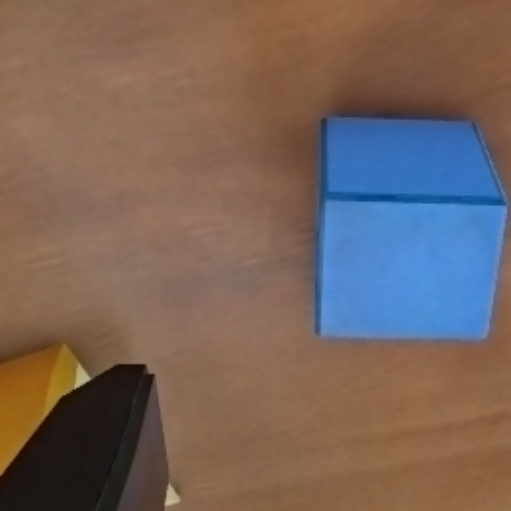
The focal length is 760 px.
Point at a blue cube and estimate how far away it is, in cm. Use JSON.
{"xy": [382, 280], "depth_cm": 12.4}
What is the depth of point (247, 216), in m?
0.153
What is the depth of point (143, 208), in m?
0.152
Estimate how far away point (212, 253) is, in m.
0.157
